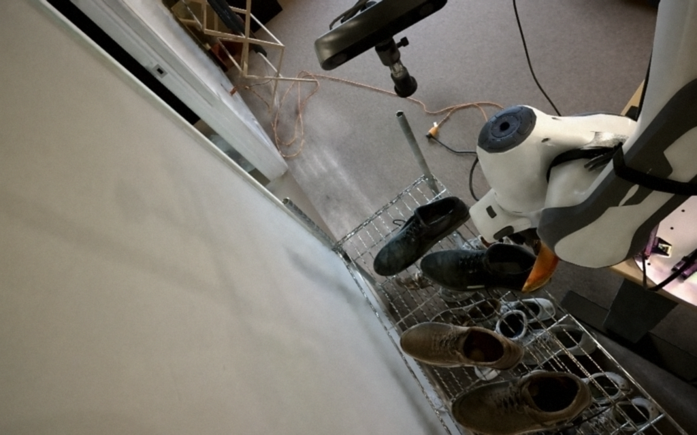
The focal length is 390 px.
What's the distance between the brown shoe located at (489, 413) and the wire shoe rack located at (297, 213)? No need to be exact. Write numbers in words.
Sixty-six centimetres
Along the viewing direction, how far away is point (122, 98)? No need to be exact. Write numbers in words.
Seventy-three centimetres
How far away does the black shoe located at (442, 266) sit from the point where this was shot? No need to be exact. Write numbers in words.
One hundred one centimetres
Pick the farther one: the brown shoe located at (489, 413) or point (364, 327).
Point (364, 327)
How far is the wire shoe rack located at (297, 213) from where the picture was taken? No need to be exact. Write numbers in words.
One hundred six centimetres
Is the camera closer to point (329, 202) than to point (455, 432)? Answer yes or no.
No
Work out how far point (568, 269) is from the camera's viewpoint. No need to be exact. Write numbers in words.
One hundred forty-eight centimetres
Does point (350, 340) appear closer to the camera than point (674, 369) in this picture? Answer yes or no.
Yes
